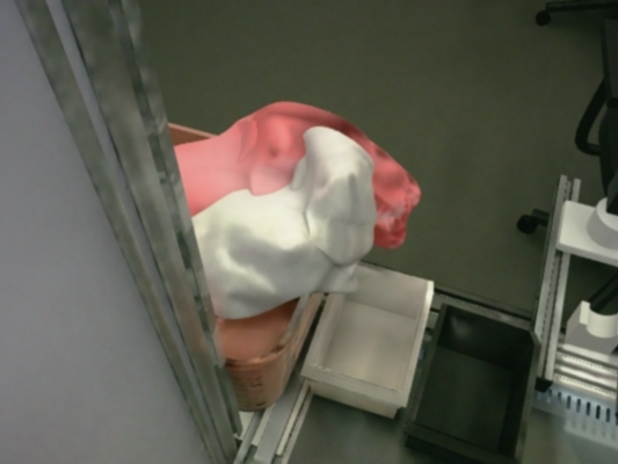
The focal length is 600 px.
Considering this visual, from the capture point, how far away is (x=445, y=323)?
727 millimetres

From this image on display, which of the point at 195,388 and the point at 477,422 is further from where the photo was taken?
the point at 477,422

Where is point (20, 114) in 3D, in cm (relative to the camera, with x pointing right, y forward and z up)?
(-10.2, 21.2, 4.1)

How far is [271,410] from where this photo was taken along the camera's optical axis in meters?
0.69

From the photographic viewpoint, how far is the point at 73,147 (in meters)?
0.25

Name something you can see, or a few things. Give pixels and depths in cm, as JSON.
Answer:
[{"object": "white parts bin", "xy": [372, 339], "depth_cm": 74.0}, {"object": "white cloth", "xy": [271, 239], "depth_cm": 56.8}, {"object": "black parts bin", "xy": [485, 399], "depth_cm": 69.4}]

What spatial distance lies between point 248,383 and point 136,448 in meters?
0.20

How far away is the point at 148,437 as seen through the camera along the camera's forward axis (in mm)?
418

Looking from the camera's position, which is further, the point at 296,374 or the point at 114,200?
the point at 296,374

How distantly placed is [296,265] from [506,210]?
142.7 cm

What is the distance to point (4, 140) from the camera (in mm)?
208

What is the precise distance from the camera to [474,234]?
179.9 cm

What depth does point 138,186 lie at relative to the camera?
0.30 metres

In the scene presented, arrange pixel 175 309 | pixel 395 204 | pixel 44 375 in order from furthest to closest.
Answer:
pixel 395 204
pixel 175 309
pixel 44 375

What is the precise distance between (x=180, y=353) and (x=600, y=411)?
0.51 m

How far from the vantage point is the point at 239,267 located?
567 millimetres

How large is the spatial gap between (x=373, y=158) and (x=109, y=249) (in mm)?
403

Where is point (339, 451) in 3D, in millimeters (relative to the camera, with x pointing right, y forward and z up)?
(33, 660, -242)
